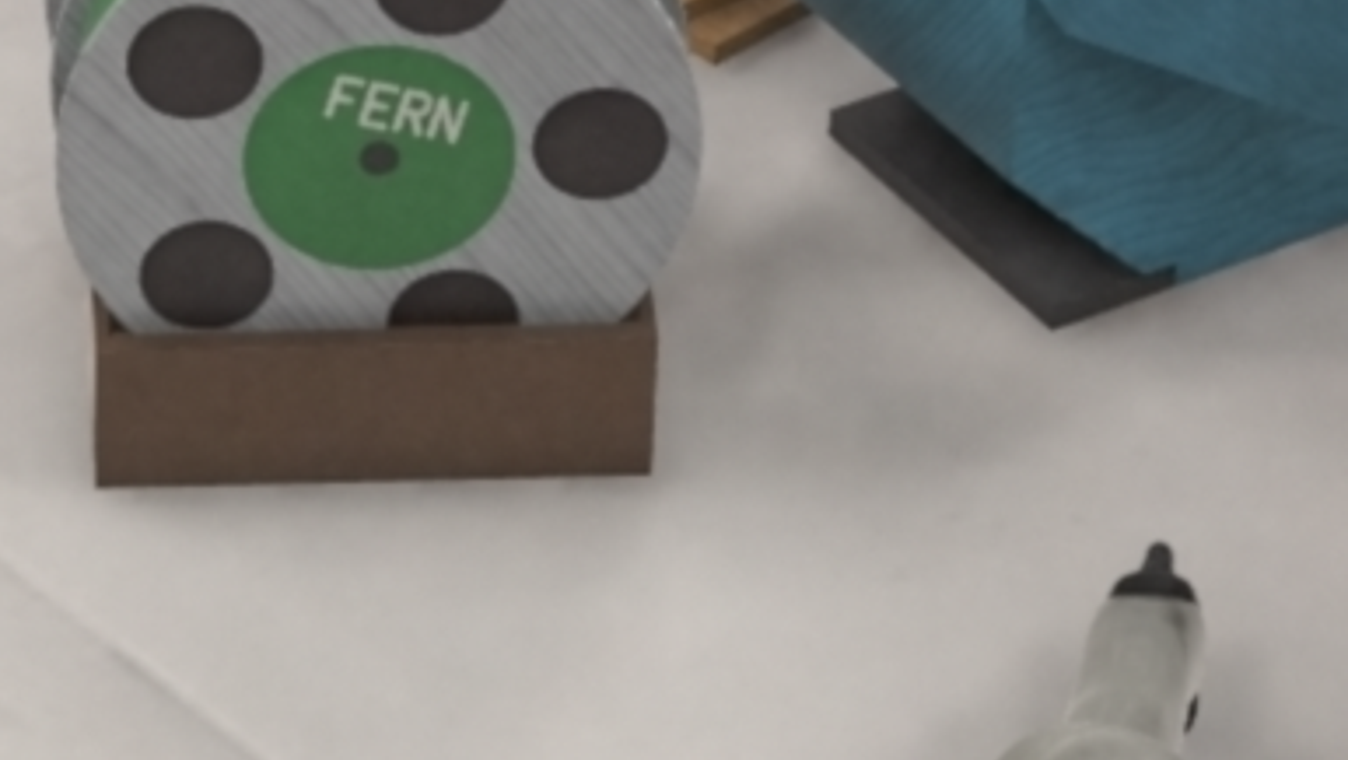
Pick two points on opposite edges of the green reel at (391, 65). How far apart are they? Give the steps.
Real size ≈ 17.2 cm
Endpoints: (49, 74), (689, 59)
Size in pixels = √((689 − 49)² + (74 − 59)²) = 640 px
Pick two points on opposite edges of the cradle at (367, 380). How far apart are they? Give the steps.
Real size ≈ 15.2 cm
Endpoints: (87, 380), (658, 380)
Size in pixels = 658 − 87 = 571 px
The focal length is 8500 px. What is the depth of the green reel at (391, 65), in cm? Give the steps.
Distance = focal length × real size / size in pixels = 8500 × 17.2 / 640 = 228.4 cm
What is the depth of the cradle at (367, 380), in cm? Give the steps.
Distance = focal length × real size / size in pixels = 8500 × 15.2 / 571 = 226.3 cm
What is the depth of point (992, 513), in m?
2.27
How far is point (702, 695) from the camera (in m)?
2.21
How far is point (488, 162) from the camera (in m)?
2.23
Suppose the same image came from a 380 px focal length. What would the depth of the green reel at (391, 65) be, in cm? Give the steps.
Distance = focal length × real size / size in pixels = 380 × 17.2 / 640 = 10.2 cm
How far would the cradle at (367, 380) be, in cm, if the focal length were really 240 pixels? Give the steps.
Distance = focal length × real size / size in pixels = 240 × 15.2 / 571 = 6.4 cm
